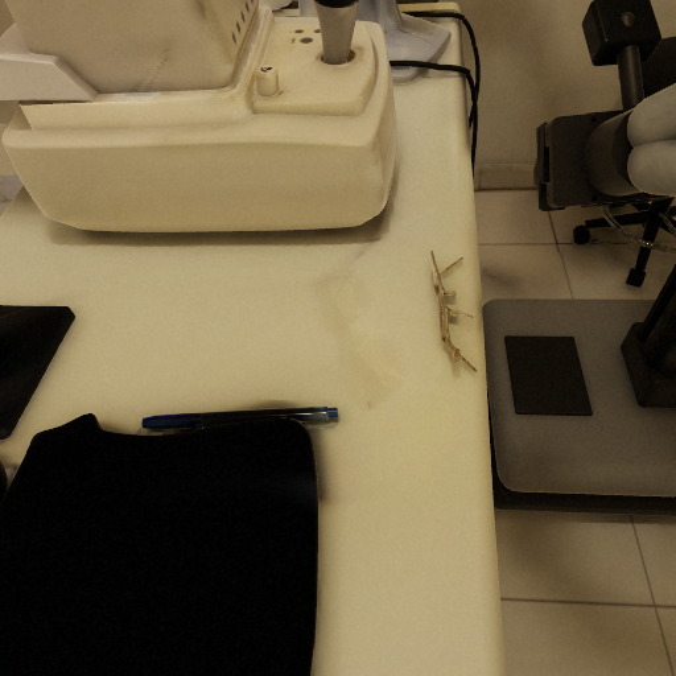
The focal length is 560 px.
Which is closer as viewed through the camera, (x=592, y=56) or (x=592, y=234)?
(x=592, y=56)

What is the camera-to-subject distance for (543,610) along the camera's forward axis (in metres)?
1.076

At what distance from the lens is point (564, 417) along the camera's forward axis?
112.0 cm

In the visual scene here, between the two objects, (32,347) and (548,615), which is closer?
(32,347)

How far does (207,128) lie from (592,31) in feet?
0.990

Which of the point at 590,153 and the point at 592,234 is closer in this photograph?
the point at 590,153

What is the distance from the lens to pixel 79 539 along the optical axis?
1.155 feet

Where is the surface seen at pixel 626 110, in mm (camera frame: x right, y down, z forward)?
(201, -159, 393)

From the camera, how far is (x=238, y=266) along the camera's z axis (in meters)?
0.537

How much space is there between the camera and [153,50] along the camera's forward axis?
1.453ft

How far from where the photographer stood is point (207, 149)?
1.535 feet

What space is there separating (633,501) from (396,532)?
92.5cm

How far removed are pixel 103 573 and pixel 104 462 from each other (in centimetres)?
7.6

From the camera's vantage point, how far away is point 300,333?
48.0cm

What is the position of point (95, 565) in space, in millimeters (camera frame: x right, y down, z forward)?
(-146, 138, 341)

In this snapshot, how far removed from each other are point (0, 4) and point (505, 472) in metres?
1.452

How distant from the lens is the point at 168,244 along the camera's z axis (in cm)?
56.3

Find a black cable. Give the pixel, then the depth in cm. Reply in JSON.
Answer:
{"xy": [466, 70], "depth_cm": 73.0}
